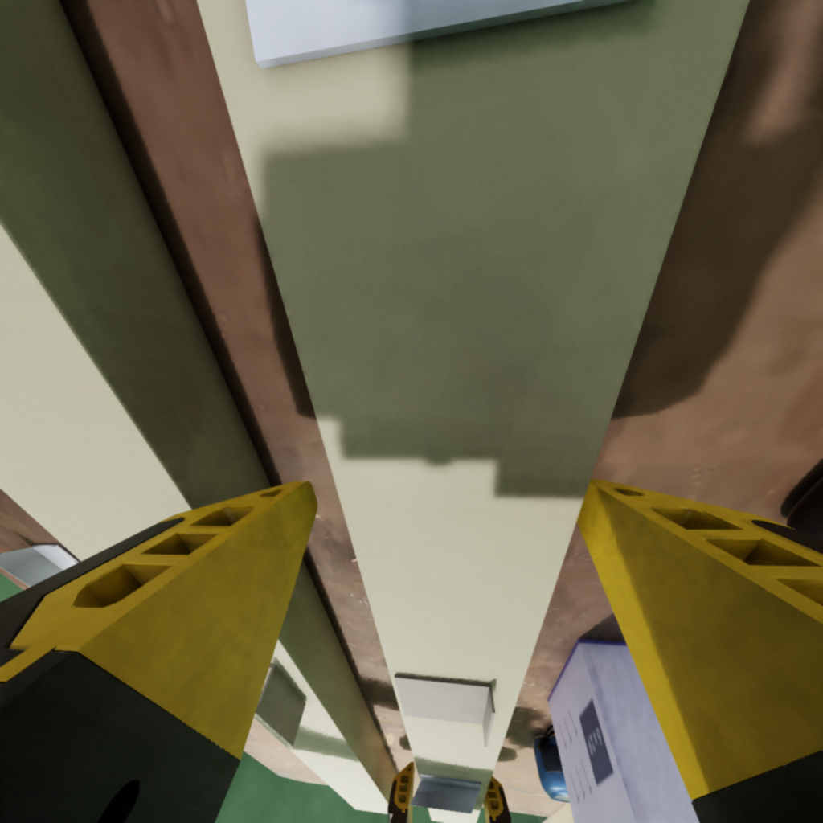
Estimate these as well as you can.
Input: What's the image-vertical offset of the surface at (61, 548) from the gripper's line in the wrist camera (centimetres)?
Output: To line the gripper up with the surface at (61, 548) in its own frame, it must move 10.8 cm down.
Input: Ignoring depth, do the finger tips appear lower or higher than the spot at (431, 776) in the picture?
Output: In the picture, the finger tips appear higher than the spot at (431, 776).
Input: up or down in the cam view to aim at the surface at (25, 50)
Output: Going by the hand-eye camera, the hand must shift toward the surface at (25, 50) up.
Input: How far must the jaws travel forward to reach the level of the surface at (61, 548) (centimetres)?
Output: Moving straight along its axis, the tool tip reaches the level of the surface at (61, 548) after 3.4 cm.
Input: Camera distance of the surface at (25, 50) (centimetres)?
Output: The surface at (25, 50) sits 5.8 cm from the camera.
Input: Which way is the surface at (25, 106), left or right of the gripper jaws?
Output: Aligning the TCP with the surface at (25, 106) requires a shift to the left.
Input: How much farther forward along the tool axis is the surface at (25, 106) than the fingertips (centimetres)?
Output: Only counting the approach direction, the surface at (25, 106) is forward of the fingertip plane by 0.9 cm.
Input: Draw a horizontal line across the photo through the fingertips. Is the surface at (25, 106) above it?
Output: Yes.
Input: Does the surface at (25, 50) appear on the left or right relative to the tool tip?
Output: Compared with the jaws, the surface at (25, 50) is off to the left.
